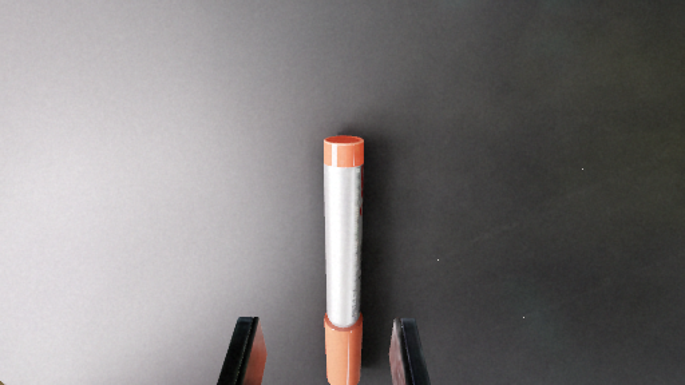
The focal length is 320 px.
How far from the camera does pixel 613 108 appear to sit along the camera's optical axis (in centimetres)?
13.4

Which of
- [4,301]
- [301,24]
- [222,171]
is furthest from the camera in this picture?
[4,301]

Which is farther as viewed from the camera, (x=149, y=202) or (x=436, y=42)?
(x=149, y=202)

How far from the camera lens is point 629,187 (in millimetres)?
146

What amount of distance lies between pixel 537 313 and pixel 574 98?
0.112m

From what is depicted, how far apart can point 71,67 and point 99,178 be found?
0.155 ft

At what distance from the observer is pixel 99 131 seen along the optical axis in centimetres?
13.9

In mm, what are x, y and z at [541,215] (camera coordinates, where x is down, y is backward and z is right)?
(11, -152, 94)

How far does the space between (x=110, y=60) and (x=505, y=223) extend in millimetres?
185

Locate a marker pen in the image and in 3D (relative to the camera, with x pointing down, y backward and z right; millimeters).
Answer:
(341, 199), at (3, -132, 0)

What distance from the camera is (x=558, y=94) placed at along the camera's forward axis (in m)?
0.132

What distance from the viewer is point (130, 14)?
0.123m

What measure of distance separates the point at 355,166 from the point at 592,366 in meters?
0.189

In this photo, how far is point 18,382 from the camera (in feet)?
0.648

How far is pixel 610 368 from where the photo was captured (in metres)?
0.188

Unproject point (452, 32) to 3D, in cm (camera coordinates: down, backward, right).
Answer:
(-6.1, -12.4, 4.2)

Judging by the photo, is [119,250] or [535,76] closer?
[535,76]

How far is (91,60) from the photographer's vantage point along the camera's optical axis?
0.129 meters
